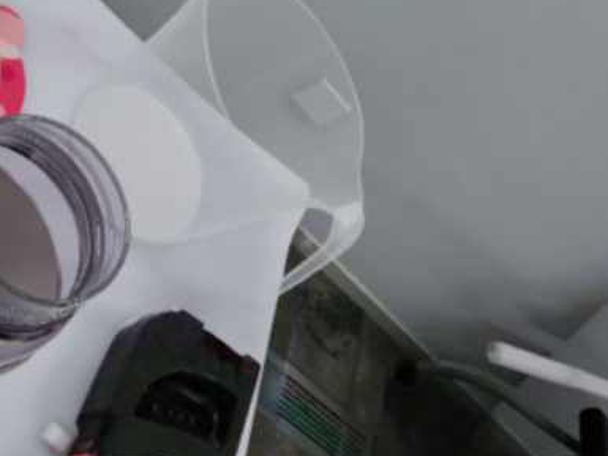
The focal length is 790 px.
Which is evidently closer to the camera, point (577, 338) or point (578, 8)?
point (578, 8)

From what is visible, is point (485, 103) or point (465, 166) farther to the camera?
point (465, 166)

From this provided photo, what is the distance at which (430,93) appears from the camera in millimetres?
1477

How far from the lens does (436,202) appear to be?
66.98 inches

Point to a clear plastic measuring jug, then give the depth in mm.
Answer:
[220, 82], 571 mm

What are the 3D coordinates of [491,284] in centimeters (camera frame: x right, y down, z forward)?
(44.8, 13.5, 188.2)

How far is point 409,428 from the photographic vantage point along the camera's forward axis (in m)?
2.06

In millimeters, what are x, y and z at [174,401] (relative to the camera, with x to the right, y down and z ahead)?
(-80, 107, 489)

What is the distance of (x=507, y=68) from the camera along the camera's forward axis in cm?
140.1

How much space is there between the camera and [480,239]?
1.76m

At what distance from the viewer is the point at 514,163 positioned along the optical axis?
1572 millimetres

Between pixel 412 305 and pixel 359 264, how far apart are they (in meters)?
0.20

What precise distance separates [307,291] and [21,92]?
1432 millimetres

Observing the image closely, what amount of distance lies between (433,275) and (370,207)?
0.884ft

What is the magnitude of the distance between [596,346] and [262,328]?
5.250 feet

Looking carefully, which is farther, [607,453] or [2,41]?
[607,453]

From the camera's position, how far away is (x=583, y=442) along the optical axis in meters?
1.84

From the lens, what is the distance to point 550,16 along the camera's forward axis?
1.30m

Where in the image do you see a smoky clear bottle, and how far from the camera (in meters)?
[11,194], 0.293 meters
